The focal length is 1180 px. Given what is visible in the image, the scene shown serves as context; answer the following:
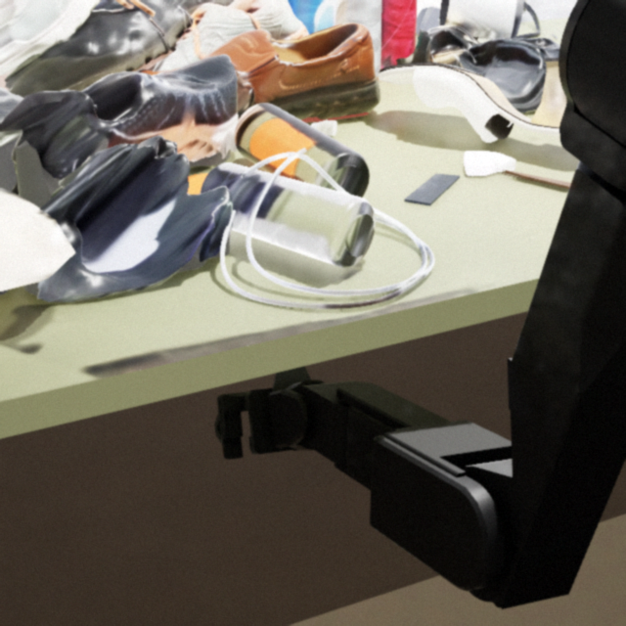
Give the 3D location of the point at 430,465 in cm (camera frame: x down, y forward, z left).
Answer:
(11.5, 89.2, -8.9)

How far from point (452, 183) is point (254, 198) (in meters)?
0.252

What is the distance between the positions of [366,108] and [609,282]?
67.7 cm

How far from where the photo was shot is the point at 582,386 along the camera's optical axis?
0.752m

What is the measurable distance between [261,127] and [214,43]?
0.244 metres

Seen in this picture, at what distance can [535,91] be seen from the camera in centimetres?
140.5

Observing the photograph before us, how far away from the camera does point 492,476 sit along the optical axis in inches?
33.31

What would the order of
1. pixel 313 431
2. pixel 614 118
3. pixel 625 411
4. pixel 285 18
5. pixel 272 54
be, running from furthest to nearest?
pixel 285 18 → pixel 272 54 → pixel 313 431 → pixel 625 411 → pixel 614 118

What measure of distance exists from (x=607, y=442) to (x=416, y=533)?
185 millimetres

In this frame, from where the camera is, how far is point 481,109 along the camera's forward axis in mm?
1252

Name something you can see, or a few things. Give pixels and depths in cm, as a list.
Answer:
- white high heeled shoe (454, 90): 125.3 cm
- cylinder (302, 222): 99.2 cm

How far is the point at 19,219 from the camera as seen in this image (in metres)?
0.941

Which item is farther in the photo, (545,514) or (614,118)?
(545,514)

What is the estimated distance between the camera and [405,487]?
918 millimetres

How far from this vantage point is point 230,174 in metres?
1.045

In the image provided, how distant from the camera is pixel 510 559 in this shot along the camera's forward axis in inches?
32.83

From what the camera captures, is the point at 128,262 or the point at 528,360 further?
the point at 128,262

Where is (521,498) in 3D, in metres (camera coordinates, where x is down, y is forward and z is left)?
(0.129, 0.816, -0.145)
